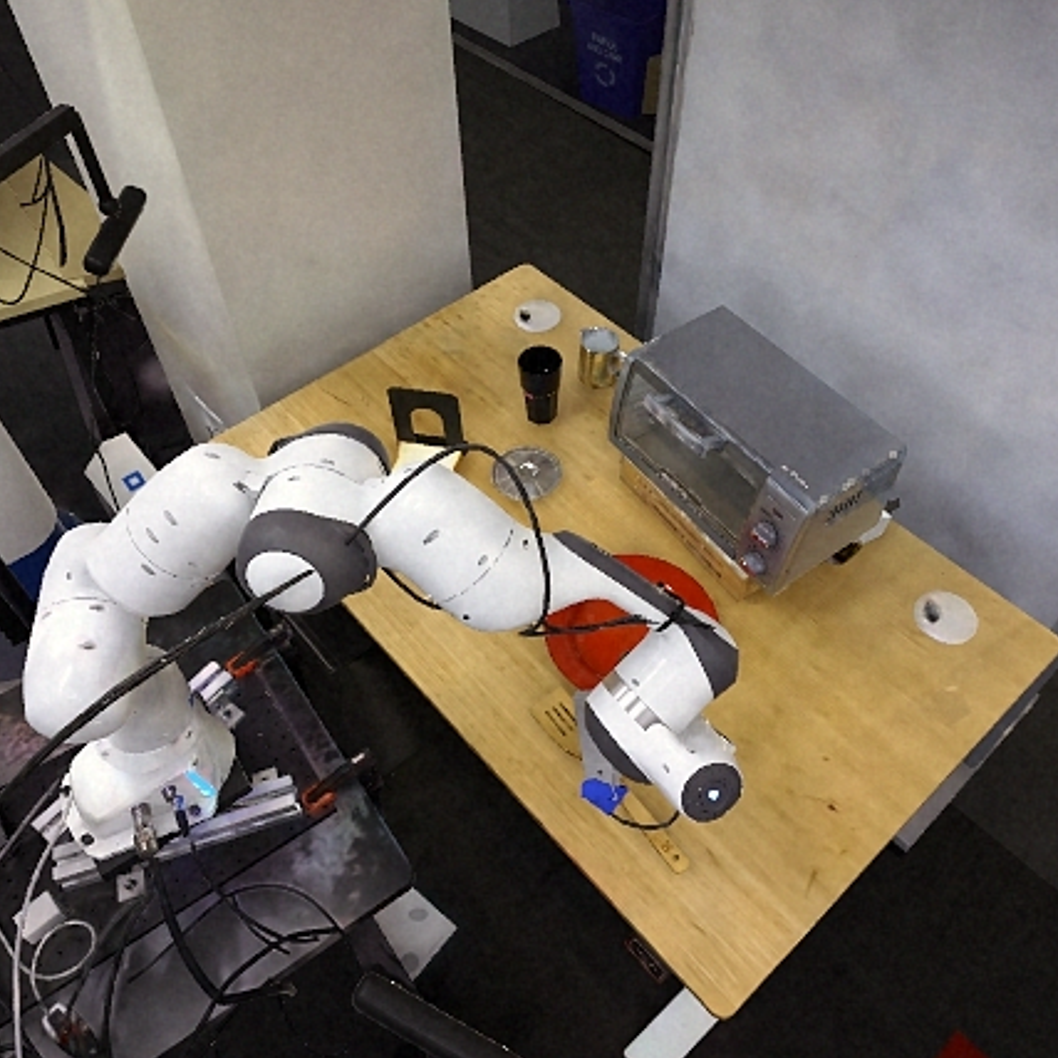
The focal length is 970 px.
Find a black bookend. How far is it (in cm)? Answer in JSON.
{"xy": [439, 402], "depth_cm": 155.8}
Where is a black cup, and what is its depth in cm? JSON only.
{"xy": [546, 370], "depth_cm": 167.4}
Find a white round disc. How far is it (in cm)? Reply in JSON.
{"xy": [947, 625], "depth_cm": 143.3}
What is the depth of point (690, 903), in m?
1.196
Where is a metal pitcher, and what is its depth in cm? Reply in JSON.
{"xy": [600, 358], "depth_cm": 170.1}
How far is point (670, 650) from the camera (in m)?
0.990
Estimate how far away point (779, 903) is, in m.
1.194
